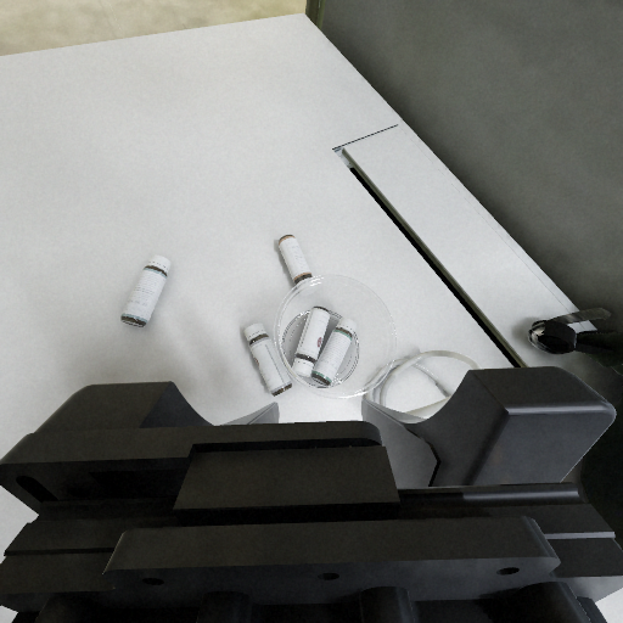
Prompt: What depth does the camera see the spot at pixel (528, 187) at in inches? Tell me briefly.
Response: 15.0 inches, roughly.

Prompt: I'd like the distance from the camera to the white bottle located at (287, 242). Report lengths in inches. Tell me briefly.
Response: It's roughly 12.4 inches from the lens.

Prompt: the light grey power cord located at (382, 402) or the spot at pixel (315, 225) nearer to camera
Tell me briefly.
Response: That would be the light grey power cord located at (382, 402).

